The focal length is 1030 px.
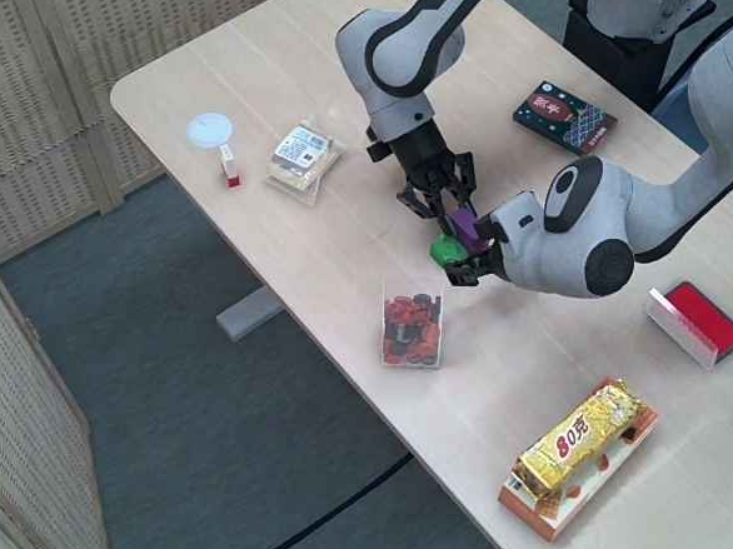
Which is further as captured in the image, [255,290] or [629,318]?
[255,290]

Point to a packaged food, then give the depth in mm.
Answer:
(302, 170), 1626 mm

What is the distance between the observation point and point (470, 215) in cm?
153.0

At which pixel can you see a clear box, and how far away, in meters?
[402,347], 1.434 meters

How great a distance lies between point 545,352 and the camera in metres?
1.492

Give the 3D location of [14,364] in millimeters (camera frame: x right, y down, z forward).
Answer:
(-577, 148, 1684)

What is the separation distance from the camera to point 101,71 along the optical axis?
2.225 meters

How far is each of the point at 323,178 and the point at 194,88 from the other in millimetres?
305

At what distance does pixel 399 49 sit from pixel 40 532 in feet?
2.902

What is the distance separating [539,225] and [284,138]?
54.8cm

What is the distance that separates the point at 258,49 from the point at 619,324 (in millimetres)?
807

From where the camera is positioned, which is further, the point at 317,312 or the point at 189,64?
the point at 189,64

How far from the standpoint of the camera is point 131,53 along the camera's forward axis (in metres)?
2.244

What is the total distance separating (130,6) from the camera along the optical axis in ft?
7.061

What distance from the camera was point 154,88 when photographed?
5.867ft

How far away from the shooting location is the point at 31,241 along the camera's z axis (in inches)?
96.48

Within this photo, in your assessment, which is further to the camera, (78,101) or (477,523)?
(78,101)

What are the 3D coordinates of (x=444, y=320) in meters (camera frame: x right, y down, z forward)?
(0.116, 0.069, 1.523)

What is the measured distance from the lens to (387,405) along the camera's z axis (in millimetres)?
1449

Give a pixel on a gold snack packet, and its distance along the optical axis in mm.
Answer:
(554, 457), 1298 mm
